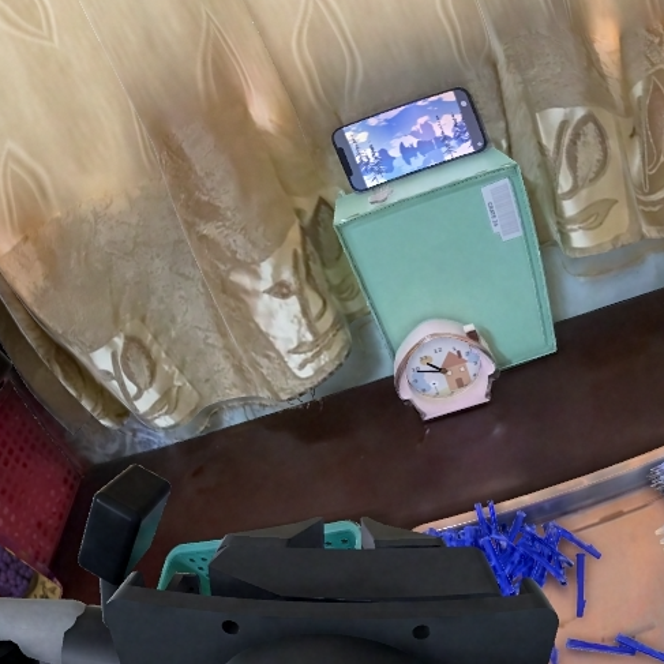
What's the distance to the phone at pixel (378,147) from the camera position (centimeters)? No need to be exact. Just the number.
50

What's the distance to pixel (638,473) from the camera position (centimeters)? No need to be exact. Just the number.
35

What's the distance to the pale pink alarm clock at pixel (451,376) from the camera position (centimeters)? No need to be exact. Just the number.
52

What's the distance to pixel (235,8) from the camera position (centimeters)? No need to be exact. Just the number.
41

